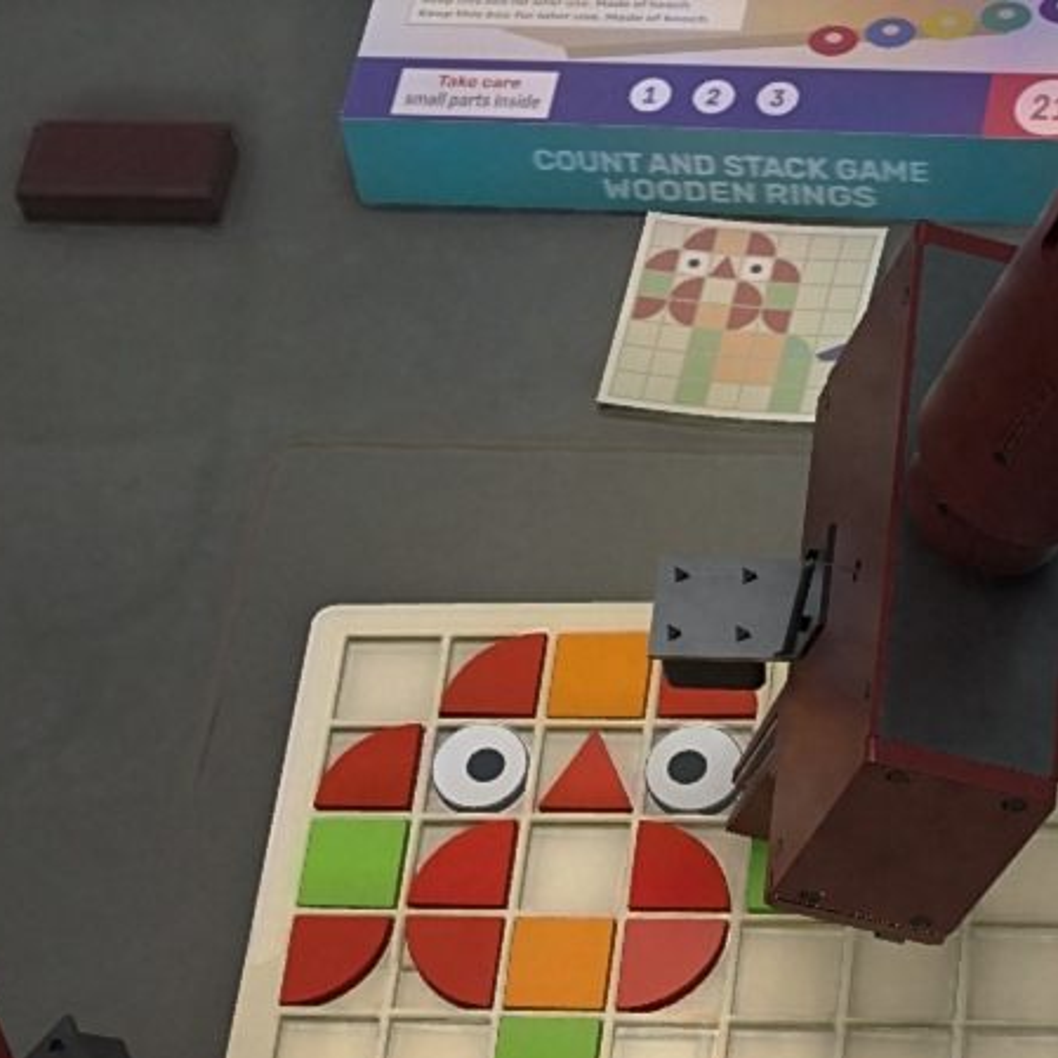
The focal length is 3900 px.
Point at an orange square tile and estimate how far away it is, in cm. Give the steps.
Location: (583, 964)
Edges: (509, 962), (612, 967)
Size in the image = √((612 − 509)² + (967 − 962)²) = 103 px
Physical size ≈ 2.7 cm
Distance = focal length × physical size ÷ size in the image = 3900 × 2.7 ÷ 103 = 102.2 cm
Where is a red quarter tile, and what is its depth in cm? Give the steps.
Location: (368, 771)
Edges: (329, 768), (418, 768)
Size in the image = 418 − 329 = 89 px
Physical size ≈ 2.4 cm
Distance = focal length × physical size ÷ size in the image = 3900 × 2.4 ÷ 89 = 105.2 cm
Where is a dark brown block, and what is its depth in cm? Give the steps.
Location: (151, 173)
Edges: (18, 177), (235, 177)
Size in the image = 235 − 18 = 217 px
Physical size ≈ 6.4 cm
Distance = focal length × physical size ÷ size in the image = 3900 × 6.4 ÷ 217 = 115.0 cm
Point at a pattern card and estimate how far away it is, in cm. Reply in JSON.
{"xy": [781, 333], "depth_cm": 107.6}
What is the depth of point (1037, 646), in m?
0.834
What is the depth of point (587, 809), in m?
1.004
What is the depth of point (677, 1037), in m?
0.970
